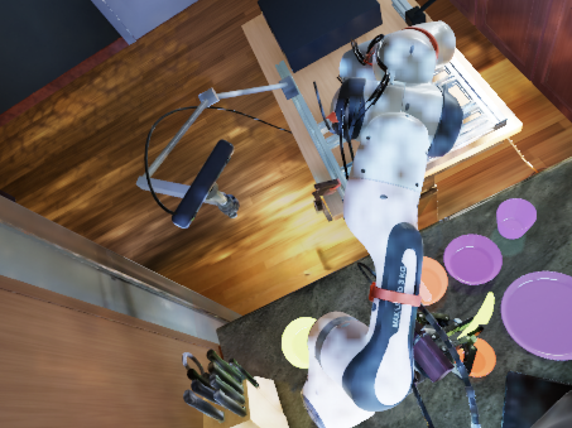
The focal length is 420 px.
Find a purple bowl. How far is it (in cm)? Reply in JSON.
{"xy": [461, 251], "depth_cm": 101.1}
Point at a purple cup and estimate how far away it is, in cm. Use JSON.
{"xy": [524, 215], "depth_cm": 96.2}
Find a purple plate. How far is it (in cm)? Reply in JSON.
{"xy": [556, 308], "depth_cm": 89.5}
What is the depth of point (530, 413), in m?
0.843
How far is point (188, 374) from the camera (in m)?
0.818
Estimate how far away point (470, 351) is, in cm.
73.3
